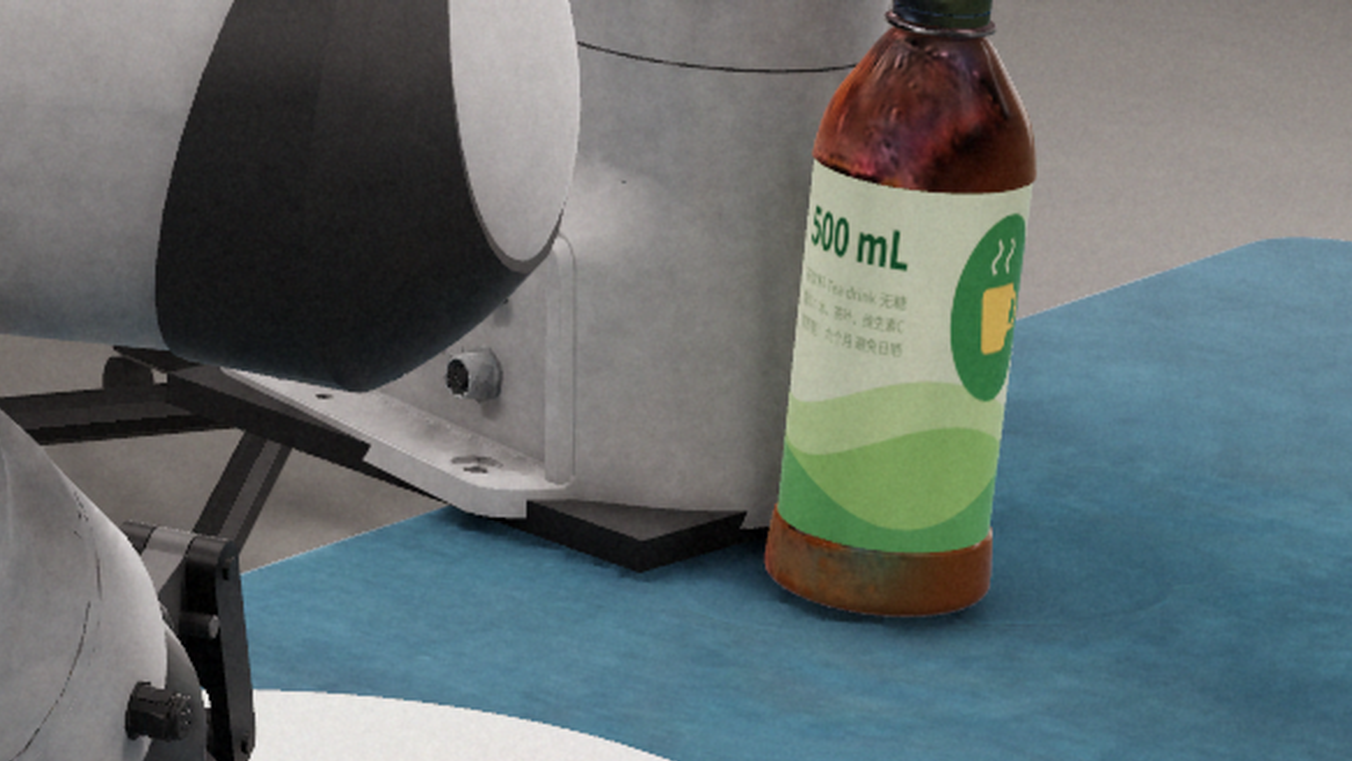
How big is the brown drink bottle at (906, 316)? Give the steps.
True size ≈ 17.3 cm
Endpoints: (872, 614), (940, 28)
Apparent size = sqrt((940 - 872)^2 + (614 - 28)^2) = 590 px
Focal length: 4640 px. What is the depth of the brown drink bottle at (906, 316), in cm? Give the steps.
Depth = focal length * true size / apparent size = 4640 * 17.3 / 590 = 136.1 cm
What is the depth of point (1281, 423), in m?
1.621
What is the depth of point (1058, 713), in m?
1.319
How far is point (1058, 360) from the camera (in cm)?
167.0
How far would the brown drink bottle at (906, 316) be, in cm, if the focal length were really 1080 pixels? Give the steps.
Depth = focal length * true size / apparent size = 1080 * 17.3 / 590 = 31.7 cm
